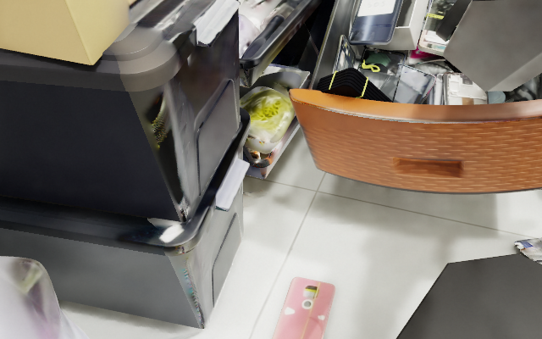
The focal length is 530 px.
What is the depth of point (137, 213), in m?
0.692
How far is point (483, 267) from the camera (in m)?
0.636
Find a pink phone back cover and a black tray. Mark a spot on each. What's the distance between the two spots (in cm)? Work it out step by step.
Pink phone back cover: pixel (309, 313), depth ~ 87.4 cm
Black tray: pixel (294, 22), depth ~ 95.1 cm
Difference across the image ~ 50.0 cm
Depth difference = 95.1 - 87.4 = 7.7 cm
Total distance = sqrt(difference across the image**2 + depth difference**2) = sqrt(50.0**2 + 7.7**2) = 50.6 cm
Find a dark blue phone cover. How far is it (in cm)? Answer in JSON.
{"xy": [381, 19], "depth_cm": 92.0}
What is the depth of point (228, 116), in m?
0.734
